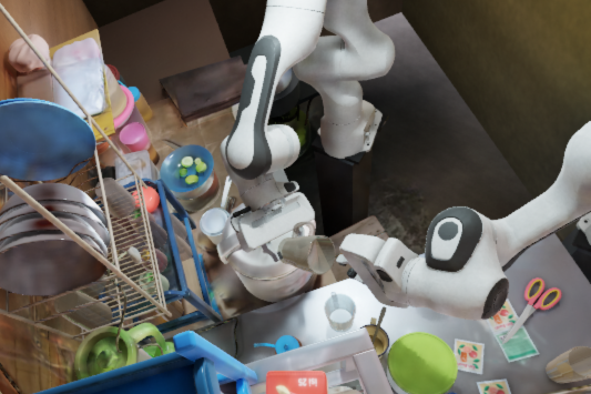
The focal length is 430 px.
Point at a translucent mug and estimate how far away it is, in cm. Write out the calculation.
Location: (298, 252)
Edge pixels: (291, 237), (329, 269)
Apparent span = √((329 − 291)² + (269 − 237)²) = 50 px
Real span ≈ 10.8 cm
Distance from the camera = focal length × real span / apparent span = 430 × 10.8 / 50 = 92.9 cm
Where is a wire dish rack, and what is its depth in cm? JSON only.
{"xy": [40, 209], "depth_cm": 53.4}
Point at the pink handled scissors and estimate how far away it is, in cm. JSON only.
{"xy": [540, 303], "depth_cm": 107.4}
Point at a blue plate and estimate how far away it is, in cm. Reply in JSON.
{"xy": [1, 129], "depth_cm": 78.1}
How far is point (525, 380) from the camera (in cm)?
102.5
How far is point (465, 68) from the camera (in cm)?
222.2
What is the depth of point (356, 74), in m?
1.09
